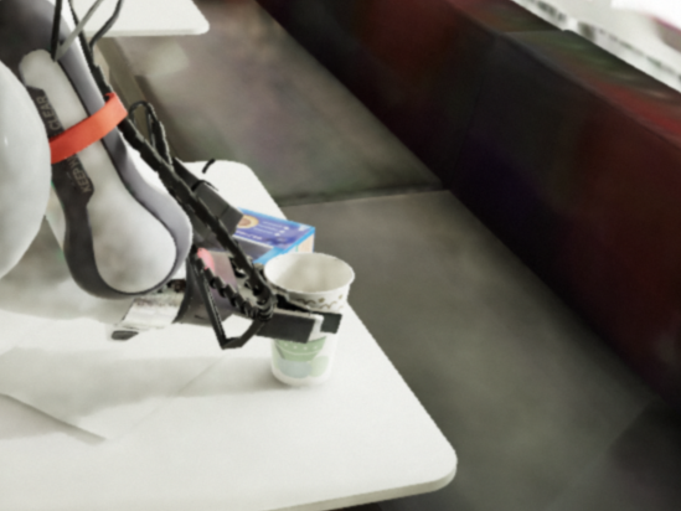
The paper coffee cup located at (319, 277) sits 118 centimetres from the camera.
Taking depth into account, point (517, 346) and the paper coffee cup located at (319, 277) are 65 centimetres apart.
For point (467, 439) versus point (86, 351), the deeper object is point (467, 439).
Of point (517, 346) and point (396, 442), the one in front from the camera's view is point (396, 442).
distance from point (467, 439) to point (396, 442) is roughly 46 centimetres
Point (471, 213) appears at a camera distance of 217 centimetres.
